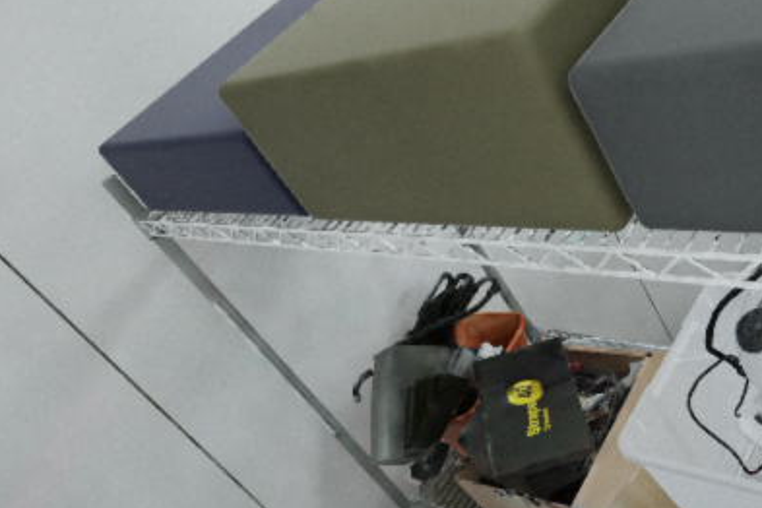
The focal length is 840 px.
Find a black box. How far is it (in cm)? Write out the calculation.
Position in the image: (543, 425)
Endpoints: (483, 422), (577, 395)
Apparent size = √((577 − 483)² + (422 − 395)²) = 98 px
Physical size ≈ 16.5 cm
Distance from the camera = focal length × physical size ÷ apparent size = 840 × 16.5 ÷ 98 = 141.4 cm
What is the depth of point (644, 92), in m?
0.55
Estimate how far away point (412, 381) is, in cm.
157.4
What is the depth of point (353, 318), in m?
1.74
